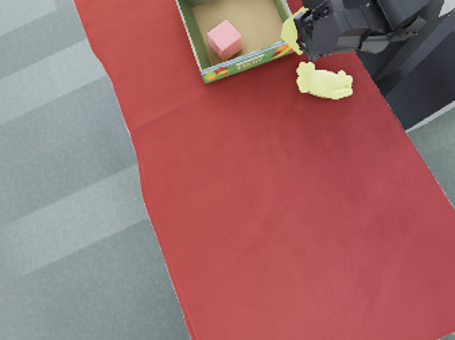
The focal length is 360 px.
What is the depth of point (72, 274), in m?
1.562
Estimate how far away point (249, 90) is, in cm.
87.8
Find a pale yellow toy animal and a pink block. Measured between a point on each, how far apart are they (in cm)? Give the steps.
Pale yellow toy animal: at (325, 85), depth ≈ 80.0 cm
Pink block: at (229, 39), depth ≈ 85.0 cm
Gap across the image ≈ 23.9 cm
Depth gap = 85.0 - 80.0 = 5.0 cm
Total distance = sqrt(gap across the image^2 + depth gap^2) = sqrt(23.9^2 + 5.0^2) = 24.4 cm
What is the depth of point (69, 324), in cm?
150.7
